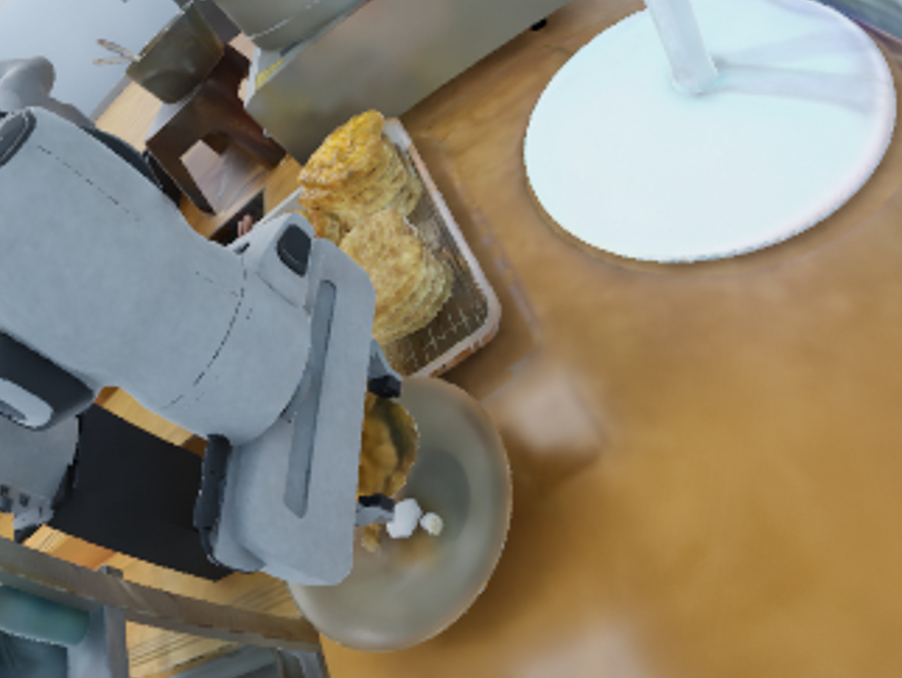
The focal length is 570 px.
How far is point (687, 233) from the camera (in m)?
0.446
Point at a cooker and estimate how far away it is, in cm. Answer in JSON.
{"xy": [371, 54], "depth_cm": 70.5}
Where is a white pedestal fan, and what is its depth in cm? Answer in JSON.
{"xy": [640, 147], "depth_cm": 51.0}
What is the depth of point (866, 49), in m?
0.452
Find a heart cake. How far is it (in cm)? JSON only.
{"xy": [351, 158], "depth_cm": 60.7}
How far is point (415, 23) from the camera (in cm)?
69.7
